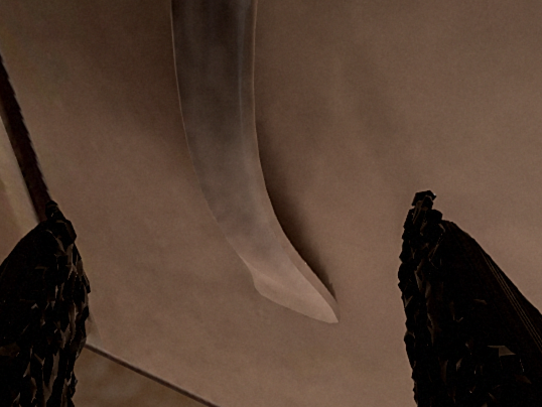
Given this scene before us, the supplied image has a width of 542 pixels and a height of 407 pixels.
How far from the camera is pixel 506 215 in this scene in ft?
0.550

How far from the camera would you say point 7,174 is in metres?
0.247

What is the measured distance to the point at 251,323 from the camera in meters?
0.244

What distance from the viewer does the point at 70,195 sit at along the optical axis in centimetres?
24.0

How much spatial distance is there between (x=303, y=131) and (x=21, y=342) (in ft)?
0.303

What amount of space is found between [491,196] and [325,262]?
0.163 ft

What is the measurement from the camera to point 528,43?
0.138 metres

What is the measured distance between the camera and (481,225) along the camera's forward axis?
17.3 cm

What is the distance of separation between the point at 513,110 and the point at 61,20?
0.291ft

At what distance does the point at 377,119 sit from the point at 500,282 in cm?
6.5

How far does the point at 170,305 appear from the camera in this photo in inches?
10.20

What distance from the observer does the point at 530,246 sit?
171mm

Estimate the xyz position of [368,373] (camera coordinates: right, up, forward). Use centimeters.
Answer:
(2.3, -4.1, 23.4)

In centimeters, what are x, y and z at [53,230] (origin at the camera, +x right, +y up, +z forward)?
(-2.5, -0.3, 11.0)

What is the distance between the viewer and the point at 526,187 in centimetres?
16.0

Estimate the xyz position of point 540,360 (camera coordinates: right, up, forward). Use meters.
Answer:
(0.025, -0.014, 0.090)
